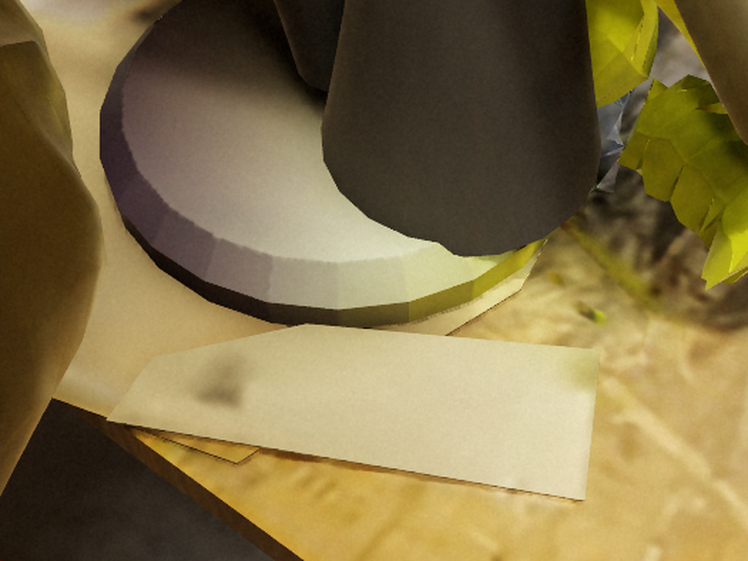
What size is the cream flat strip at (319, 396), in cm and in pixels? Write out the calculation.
Physical span: about 11.8 cm
Endpoints: (136, 377), (592, 425)
Span in pixels = sqrt((592 - 136)^2 + (425 - 377)^2) = 459 px
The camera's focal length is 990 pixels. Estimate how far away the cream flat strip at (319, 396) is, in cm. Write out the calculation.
Distance from the camera = focal length * physical span / span in pixels = 990 * 11.8 / 459 = 25.5 cm
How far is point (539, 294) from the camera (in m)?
0.279
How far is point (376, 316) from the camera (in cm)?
26.3
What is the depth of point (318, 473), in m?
0.248
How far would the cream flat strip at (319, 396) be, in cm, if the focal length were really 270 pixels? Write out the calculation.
Distance from the camera = focal length * physical span / span in pixels = 270 * 11.8 / 459 = 6.9 cm
